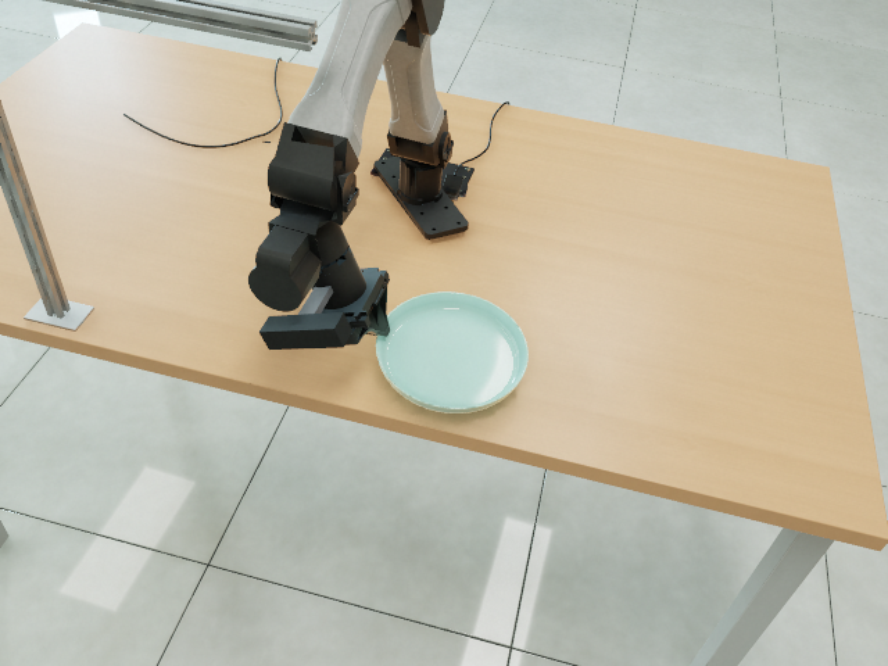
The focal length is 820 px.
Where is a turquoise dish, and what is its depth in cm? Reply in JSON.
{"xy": [425, 350], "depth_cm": 100.1}
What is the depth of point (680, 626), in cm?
157.9
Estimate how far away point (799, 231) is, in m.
1.274
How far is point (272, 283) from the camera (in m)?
0.797
